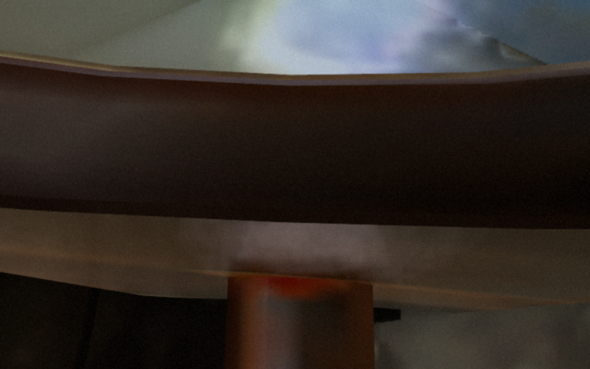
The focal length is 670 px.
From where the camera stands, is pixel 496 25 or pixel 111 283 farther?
pixel 111 283

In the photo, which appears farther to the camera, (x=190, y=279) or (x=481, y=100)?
(x=190, y=279)

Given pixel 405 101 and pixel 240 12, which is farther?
pixel 240 12

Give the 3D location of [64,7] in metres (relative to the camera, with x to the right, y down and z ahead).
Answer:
(-0.023, -0.018, 0.067)

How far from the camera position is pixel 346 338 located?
0.07 metres

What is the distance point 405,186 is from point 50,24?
45 mm

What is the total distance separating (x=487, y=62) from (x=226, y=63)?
25 millimetres

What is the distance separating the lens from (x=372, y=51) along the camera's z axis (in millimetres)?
66

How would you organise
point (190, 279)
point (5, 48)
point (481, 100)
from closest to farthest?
point (481, 100), point (5, 48), point (190, 279)

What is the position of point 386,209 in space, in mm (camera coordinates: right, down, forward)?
(5, 1, 37)

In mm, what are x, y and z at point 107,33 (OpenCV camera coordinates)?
(-19, -16, 69)

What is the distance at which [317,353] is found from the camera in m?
0.07

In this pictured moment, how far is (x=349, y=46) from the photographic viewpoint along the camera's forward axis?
67 millimetres

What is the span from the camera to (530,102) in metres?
0.04

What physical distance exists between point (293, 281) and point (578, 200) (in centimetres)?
4.4

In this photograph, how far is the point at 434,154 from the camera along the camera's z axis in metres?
0.04

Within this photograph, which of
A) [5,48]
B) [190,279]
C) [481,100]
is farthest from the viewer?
[190,279]

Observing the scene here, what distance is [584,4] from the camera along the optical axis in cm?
6.3

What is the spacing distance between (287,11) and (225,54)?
1.1cm

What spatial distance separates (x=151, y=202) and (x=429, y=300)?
76 millimetres

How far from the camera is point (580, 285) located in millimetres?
68

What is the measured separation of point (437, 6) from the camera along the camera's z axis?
7.2 centimetres

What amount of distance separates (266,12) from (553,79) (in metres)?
0.04
